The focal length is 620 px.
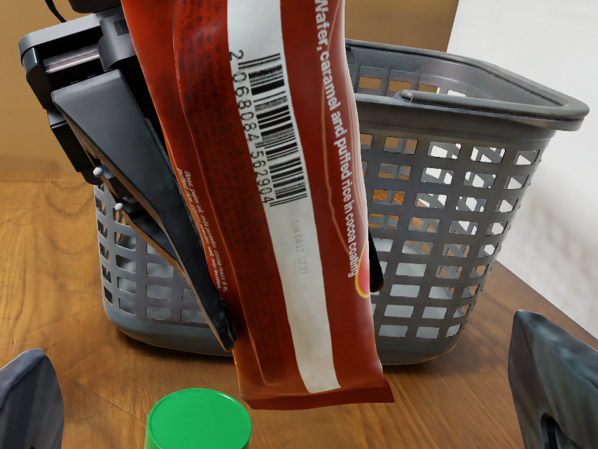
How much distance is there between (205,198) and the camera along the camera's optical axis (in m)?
0.14

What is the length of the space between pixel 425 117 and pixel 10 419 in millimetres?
437

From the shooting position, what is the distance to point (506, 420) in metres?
0.58

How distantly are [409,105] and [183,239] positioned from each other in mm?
332

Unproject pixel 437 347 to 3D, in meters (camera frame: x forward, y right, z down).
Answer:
(0.602, 0.130, 0.115)

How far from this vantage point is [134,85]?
0.601 feet

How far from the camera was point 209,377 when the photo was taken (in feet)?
1.86

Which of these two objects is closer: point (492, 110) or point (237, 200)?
point (237, 200)

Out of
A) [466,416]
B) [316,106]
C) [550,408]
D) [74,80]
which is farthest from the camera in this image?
[466,416]

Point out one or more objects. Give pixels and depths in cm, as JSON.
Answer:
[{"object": "gray plastic basket", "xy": [418, 316], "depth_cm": 57.9}]

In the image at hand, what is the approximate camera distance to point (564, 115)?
481 millimetres

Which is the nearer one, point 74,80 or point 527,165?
point 74,80

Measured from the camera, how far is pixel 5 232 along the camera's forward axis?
2.472ft

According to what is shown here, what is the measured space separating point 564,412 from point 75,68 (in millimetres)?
161

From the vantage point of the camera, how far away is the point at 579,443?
0.251 feet

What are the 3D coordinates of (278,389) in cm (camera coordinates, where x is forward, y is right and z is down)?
(19.3, -0.6, 5.0)

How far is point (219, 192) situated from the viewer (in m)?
0.13

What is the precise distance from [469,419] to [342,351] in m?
0.44
